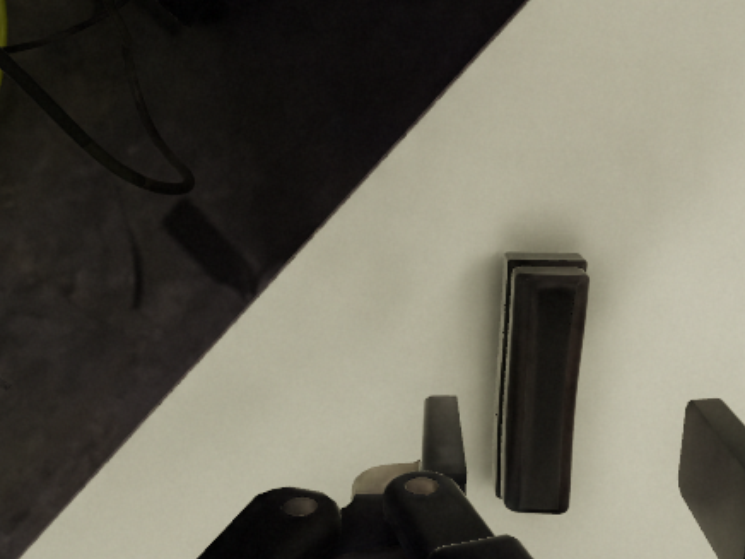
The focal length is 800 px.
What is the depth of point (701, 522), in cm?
15.6
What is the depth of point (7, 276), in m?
1.00
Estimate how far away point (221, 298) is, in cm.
100.7
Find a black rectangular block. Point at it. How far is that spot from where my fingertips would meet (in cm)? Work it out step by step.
Where the fingertips would meet: pixel (565, 433), depth ≈ 17.0 cm
Black rectangular block: pixel (547, 423), depth ≈ 19.9 cm
Forward = object depth − fingertip depth = 19.9 − 17.0 = 2.9 cm
Right of the fingertips ≈ 0.1 cm
Down from the fingertips ≈ 0.0 cm
Straight-line distance = √(forward² + right² + down²) = √(2.9² + 0.1² + 0.0²) = 2.9 cm
